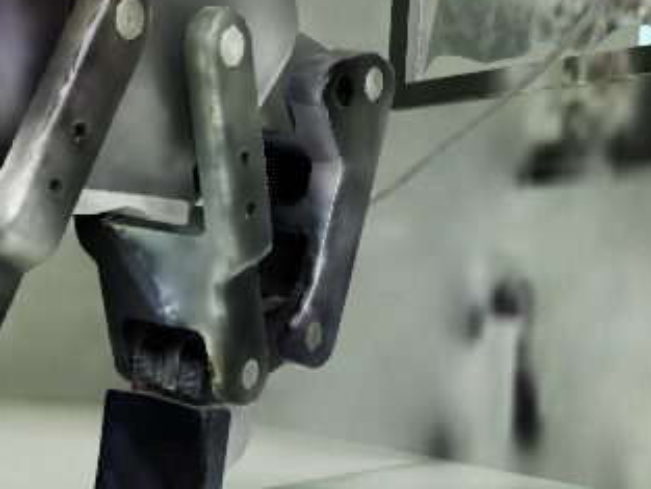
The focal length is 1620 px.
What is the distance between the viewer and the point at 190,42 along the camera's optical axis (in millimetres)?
251

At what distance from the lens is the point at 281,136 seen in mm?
296

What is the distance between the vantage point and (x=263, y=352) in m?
0.278

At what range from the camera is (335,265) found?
0.294 meters

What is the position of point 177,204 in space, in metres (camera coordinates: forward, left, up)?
(0.256, 0.023, 0.006)

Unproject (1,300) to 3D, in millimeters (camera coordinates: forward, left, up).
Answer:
(223, 45, -8)

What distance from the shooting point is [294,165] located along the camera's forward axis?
0.306 meters

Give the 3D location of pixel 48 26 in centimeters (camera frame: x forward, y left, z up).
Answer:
(22.8, 3.9, 3.0)

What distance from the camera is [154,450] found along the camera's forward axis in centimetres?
27.7

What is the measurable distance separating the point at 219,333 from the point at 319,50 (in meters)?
0.059

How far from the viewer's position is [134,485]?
27.9cm

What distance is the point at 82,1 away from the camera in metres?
0.230

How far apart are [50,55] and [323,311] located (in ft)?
0.274

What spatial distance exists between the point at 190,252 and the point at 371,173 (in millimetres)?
48

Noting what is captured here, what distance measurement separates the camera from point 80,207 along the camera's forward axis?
0.779 feet
